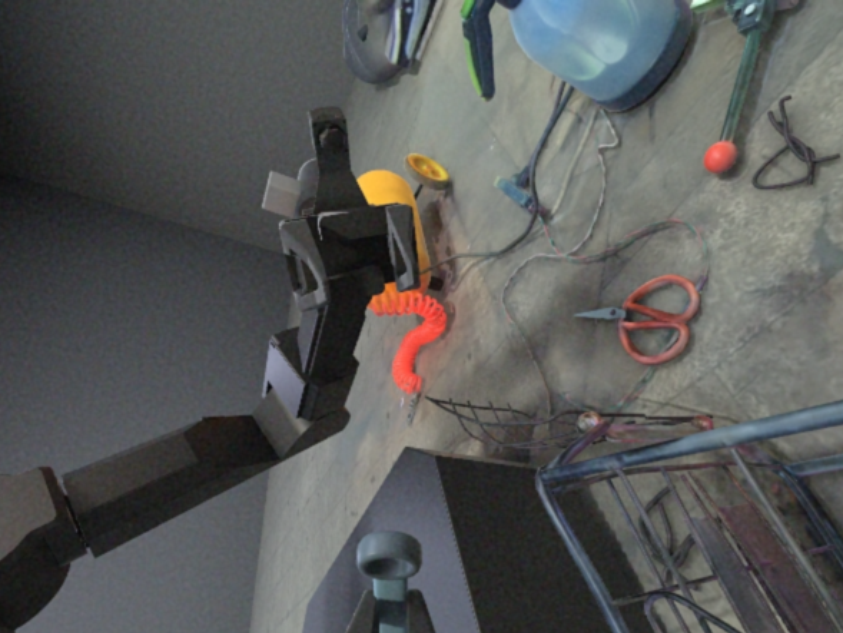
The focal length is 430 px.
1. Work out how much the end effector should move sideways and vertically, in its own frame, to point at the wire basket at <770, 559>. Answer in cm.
right 25.4 cm, down 14.5 cm
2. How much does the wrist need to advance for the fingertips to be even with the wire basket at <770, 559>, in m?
approx. 0.145 m
